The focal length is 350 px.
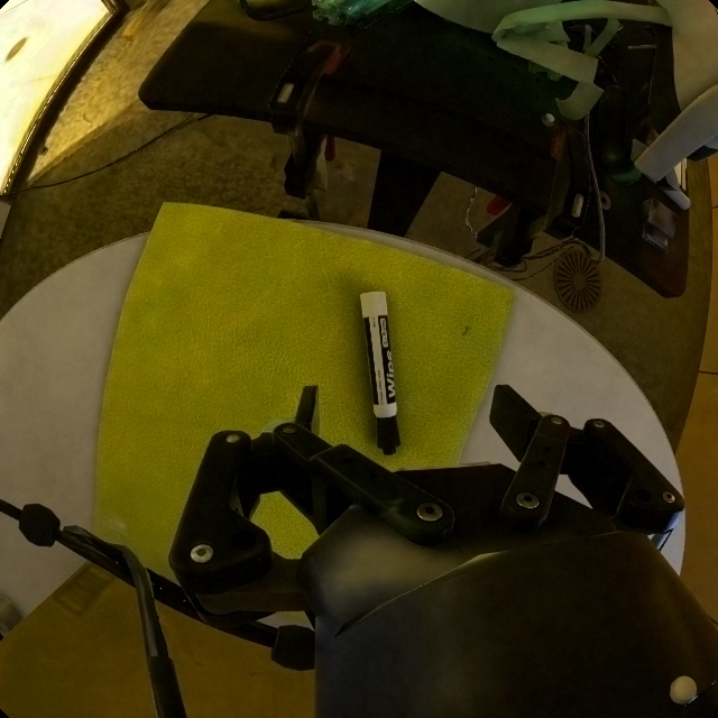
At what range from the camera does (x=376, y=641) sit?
1.43 inches

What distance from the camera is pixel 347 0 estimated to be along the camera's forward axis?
0.187m

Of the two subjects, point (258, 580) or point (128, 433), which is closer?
point (258, 580)

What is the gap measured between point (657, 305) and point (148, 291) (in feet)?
5.184

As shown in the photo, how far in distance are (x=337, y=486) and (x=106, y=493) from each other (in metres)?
0.321

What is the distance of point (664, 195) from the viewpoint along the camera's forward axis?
0.808 ft

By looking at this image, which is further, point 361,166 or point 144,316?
point 361,166

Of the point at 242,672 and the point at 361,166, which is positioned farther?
the point at 361,166

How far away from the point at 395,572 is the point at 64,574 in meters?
0.513

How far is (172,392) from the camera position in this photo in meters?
0.259

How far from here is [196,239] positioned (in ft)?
0.828

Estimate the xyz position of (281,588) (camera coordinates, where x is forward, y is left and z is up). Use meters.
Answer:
(0.062, 0.017, -0.050)

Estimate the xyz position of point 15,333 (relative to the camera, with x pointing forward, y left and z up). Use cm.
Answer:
(25.4, 39.3, 2.9)

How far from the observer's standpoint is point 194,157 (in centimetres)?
93.3

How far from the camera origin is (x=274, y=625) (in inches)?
11.08

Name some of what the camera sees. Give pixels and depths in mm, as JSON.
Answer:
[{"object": "cord", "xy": [598, 205], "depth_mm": 223}]

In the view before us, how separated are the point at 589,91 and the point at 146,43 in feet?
5.980

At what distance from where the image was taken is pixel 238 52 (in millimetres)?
227
